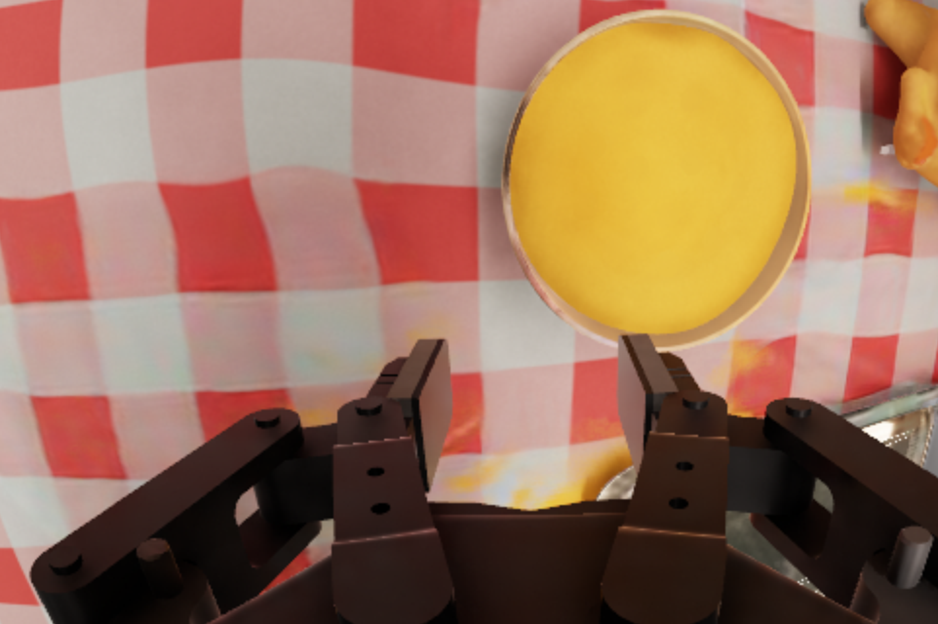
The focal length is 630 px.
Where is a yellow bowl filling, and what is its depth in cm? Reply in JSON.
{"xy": [623, 301], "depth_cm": 22.0}
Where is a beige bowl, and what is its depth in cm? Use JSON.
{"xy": [775, 270], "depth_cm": 22.4}
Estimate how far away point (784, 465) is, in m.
0.10
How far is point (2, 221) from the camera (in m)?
0.19
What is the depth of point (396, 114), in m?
0.23
